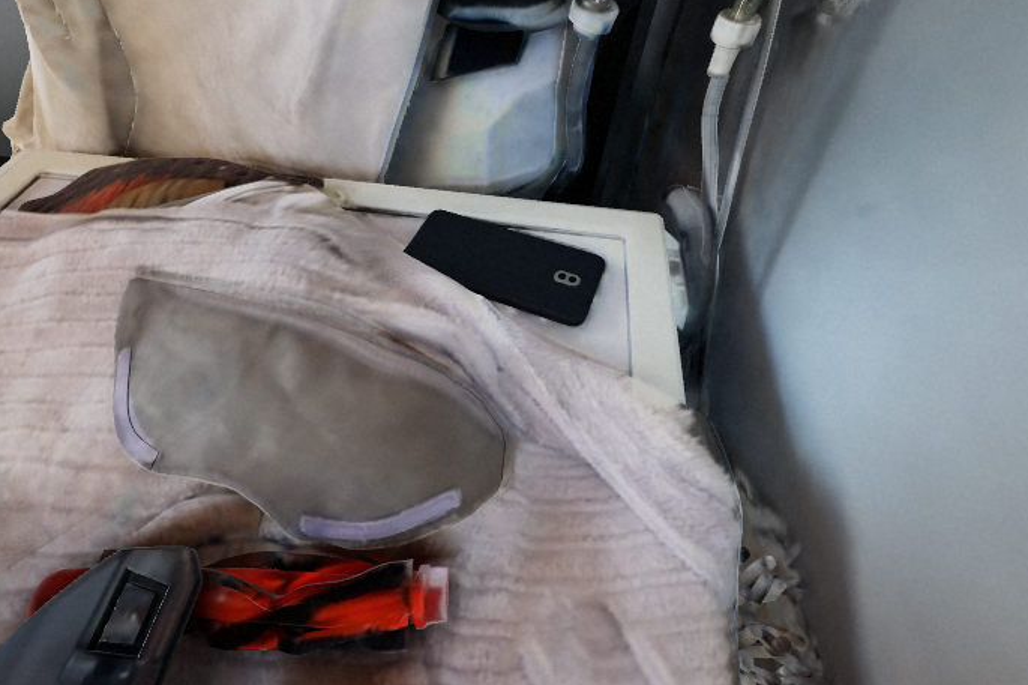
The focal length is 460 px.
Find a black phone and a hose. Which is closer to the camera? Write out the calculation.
Black phone: at (500, 265), depth ≈ 35.5 cm
Hose: at (709, 162), depth ≈ 40.1 cm
Depths: 35.5 < 40.1
Closer to the camera: black phone
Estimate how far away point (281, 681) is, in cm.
21.1
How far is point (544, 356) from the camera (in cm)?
28.8
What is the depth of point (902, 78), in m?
0.258
